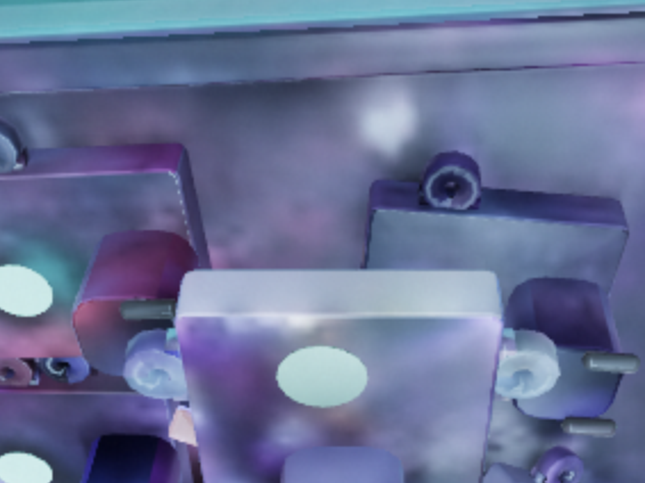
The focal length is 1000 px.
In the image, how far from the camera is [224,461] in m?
0.121

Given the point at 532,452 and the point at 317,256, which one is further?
the point at 532,452

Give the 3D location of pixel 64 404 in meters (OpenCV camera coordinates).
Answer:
(-0.043, 0.027, 0.168)

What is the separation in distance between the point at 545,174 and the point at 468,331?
0.150 ft

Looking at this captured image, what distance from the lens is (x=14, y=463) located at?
17.7cm

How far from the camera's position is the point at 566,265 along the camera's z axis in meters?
0.144

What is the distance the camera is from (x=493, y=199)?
0.142 metres

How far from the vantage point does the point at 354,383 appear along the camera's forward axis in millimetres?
111

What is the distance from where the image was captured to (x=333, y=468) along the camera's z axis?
0.117 meters

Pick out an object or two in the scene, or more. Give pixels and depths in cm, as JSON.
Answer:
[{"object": "module", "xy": [415, 383], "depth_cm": 11.1}]

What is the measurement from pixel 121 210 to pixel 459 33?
0.056m

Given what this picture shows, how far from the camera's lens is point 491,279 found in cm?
10.8

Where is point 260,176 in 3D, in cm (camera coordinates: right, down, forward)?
(-0.9, -0.9, 14.6)

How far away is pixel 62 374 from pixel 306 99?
6.4cm

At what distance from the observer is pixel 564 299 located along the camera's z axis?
142 mm

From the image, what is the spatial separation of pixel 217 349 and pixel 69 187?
0.143ft
